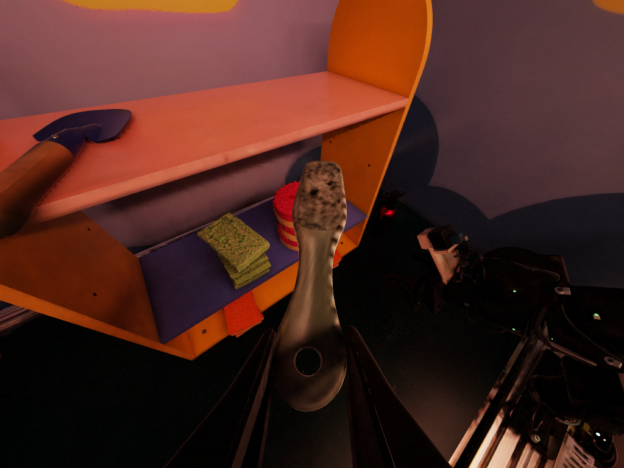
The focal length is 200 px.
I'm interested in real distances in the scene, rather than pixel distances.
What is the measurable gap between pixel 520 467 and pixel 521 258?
39.7cm

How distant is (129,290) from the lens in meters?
0.314

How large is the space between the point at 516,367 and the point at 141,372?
82.0cm

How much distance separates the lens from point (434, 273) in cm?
34.7

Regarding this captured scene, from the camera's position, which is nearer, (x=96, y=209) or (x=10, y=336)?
(x=96, y=209)

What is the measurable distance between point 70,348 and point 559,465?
97.2cm

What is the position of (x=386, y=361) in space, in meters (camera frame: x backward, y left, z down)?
(-0.433, -0.162, 0.278)

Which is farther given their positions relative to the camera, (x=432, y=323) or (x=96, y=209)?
(x=432, y=323)

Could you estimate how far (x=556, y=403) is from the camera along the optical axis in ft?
1.169

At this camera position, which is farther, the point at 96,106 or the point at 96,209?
the point at 96,209

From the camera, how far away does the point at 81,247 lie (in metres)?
0.260

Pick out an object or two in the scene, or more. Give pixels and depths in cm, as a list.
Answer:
- blue shovel [23,175]: 13.0 cm
- red spray bottle [384,224]: 60.7 cm
- grey paddle-shaped brush [311,323]: 9.6 cm
- green cleaning sponge [227,228]: 36.1 cm

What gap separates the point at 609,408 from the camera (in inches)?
11.28

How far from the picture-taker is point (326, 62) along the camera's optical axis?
0.500 m

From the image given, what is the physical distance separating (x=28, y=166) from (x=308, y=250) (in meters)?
0.199

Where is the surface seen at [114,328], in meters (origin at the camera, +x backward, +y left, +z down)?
(-0.242, 0.241, 0.116)

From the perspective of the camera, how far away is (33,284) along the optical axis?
0.173 meters

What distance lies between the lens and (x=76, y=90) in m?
0.298
